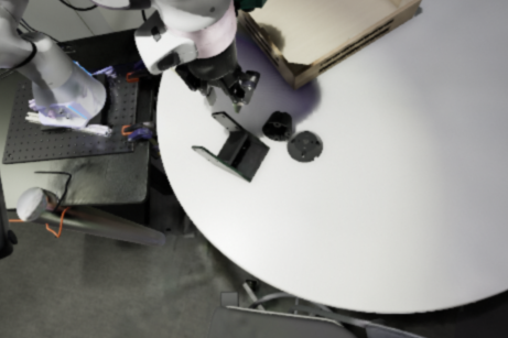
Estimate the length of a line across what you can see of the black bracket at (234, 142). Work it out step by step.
Physical size ≈ 9.5 cm
Endpoints: (219, 167), (243, 128)
Size in the image = √((243 - 219)² + (167 - 128)²) = 46 px
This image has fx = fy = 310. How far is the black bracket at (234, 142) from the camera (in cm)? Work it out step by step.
Depth = focal length · physical size / size in the image = 310 · 9.5 / 46 = 64.0 cm
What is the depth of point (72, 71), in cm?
78.8
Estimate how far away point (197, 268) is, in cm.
170.2
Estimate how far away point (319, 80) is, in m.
0.681
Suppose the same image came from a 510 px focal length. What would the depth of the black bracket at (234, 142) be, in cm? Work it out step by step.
Depth = focal length · physical size / size in the image = 510 · 9.5 / 46 = 105.3 cm
